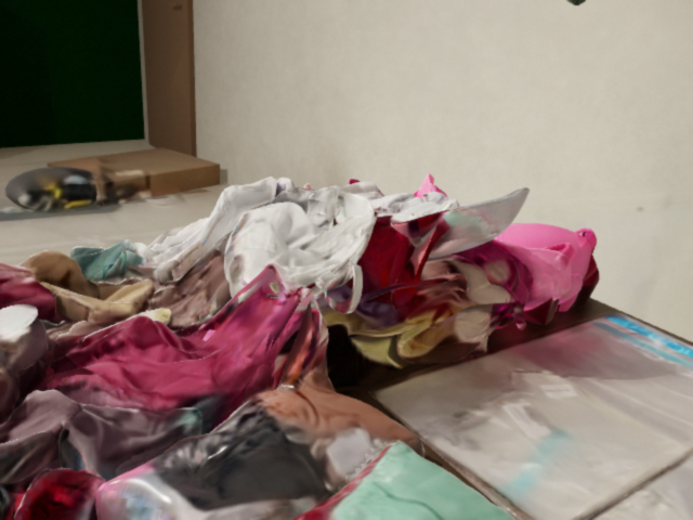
From the lens, the tan undergarment at (x=110, y=308) is about 552 mm away.
A straight line from pixel (x=414, y=468) to the tan undergarment at (x=110, y=308) would be 295 mm long.
The Euclidean distance from pixel (x=641, y=337) to pixel (x=507, y=478) measures 346 mm.
